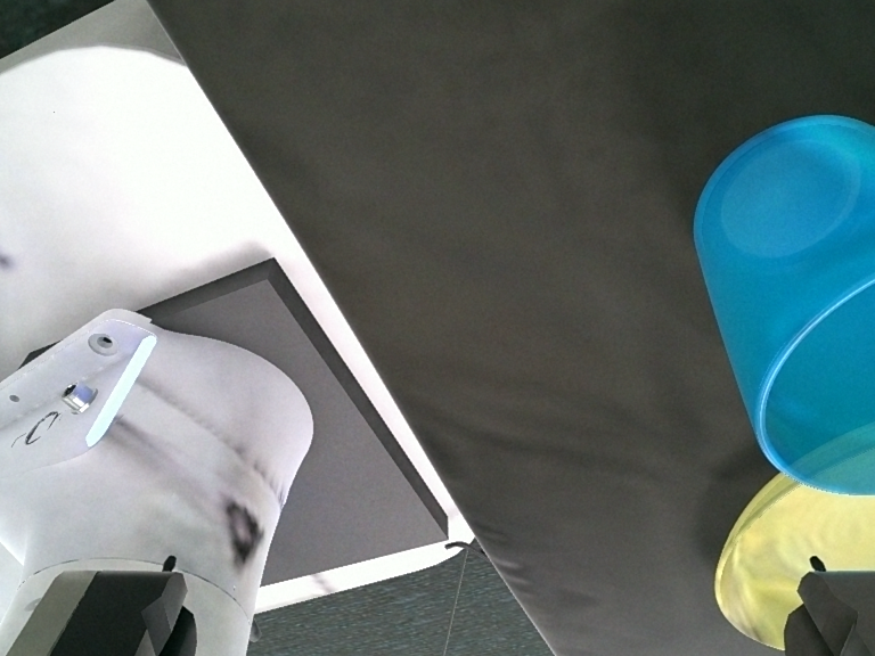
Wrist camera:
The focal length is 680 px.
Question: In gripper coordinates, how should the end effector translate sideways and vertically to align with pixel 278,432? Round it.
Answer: 10 cm left; 16 cm down

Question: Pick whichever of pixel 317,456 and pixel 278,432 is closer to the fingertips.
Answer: pixel 278,432

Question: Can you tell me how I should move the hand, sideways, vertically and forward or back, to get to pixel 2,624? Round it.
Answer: 19 cm left; 17 cm down; 13 cm forward

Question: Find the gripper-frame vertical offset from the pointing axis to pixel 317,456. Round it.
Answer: 22 cm down

